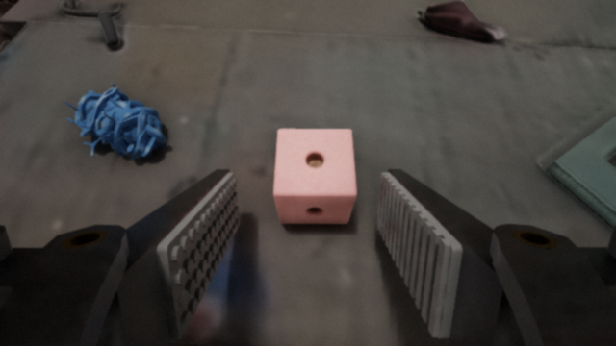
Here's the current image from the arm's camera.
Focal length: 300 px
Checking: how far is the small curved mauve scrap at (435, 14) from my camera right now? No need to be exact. 19 cm
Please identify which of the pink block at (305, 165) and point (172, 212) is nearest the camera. point (172, 212)
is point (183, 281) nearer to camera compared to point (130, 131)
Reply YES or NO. YES
